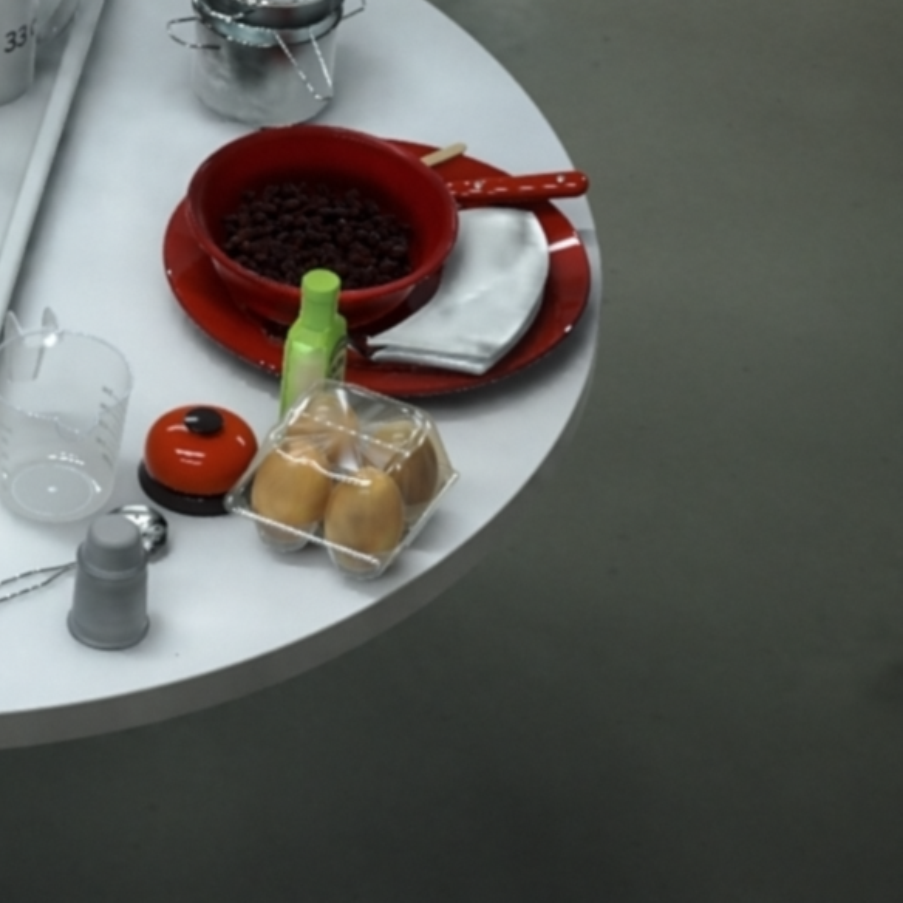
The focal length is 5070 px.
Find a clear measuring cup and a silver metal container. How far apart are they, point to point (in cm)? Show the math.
Clear measuring cup: at (44, 373), depth ≈ 288.9 cm
Silver metal container: at (249, 14), depth ≈ 314.4 cm
Offset in the image plane ≈ 25.2 cm
Depth offset = 314.4 - 288.9 = 25.5 cm
Distance = √(offset in the image plane² + depth offset²) = √(25.2² + 25.5²) = 35.9 cm
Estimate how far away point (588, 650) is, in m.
3.941
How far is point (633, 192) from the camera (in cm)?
443.8
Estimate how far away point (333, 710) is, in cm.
386.9
